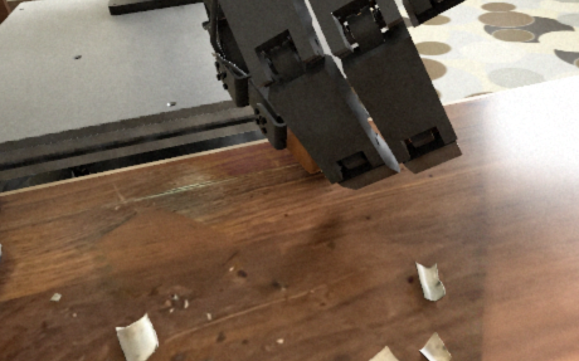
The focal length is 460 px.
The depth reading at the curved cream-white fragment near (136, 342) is 170 millimetres.
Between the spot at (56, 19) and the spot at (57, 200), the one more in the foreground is the spot at (57, 200).
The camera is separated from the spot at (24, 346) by 175 millimetres.
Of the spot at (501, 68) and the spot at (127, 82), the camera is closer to the spot at (127, 82).
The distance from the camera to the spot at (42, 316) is 186 millimetres.
